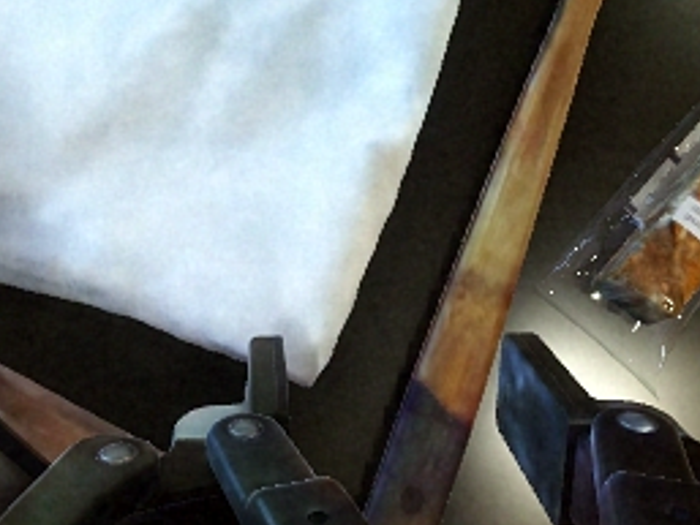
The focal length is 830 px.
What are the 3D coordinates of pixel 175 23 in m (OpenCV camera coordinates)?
(-0.056, -0.076, 0.257)

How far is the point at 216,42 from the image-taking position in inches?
10.25

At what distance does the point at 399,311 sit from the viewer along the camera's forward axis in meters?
0.27

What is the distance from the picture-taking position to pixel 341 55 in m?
0.27

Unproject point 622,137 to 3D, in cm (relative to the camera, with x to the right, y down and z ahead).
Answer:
(9.1, -4.3, 29.3)

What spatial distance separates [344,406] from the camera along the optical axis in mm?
268

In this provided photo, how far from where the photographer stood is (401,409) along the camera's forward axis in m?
0.26

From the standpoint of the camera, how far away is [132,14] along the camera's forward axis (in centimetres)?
25.6

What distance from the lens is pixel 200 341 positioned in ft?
0.83

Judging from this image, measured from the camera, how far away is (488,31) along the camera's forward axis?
0.952ft

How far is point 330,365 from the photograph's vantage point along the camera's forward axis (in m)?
0.27
